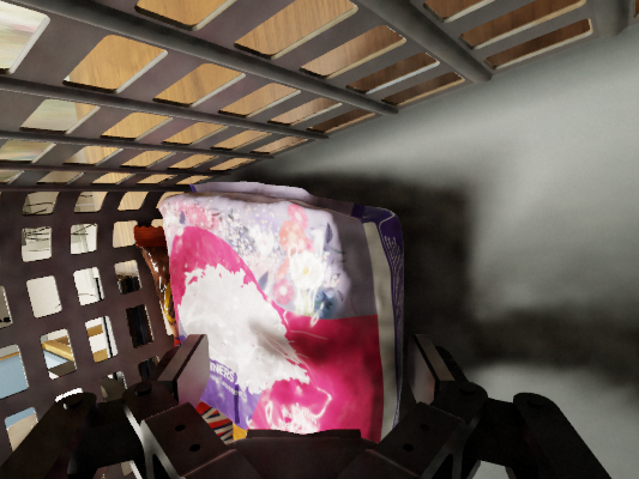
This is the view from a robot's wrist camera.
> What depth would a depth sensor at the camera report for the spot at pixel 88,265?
231 millimetres.
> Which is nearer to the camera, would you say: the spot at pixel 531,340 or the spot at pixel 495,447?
The spot at pixel 495,447.
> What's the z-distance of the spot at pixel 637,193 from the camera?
130 millimetres.
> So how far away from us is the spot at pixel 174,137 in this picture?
322 millimetres.
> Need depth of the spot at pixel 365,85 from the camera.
211 millimetres.
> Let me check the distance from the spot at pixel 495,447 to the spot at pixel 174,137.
304 millimetres.
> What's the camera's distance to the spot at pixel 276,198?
174 millimetres.
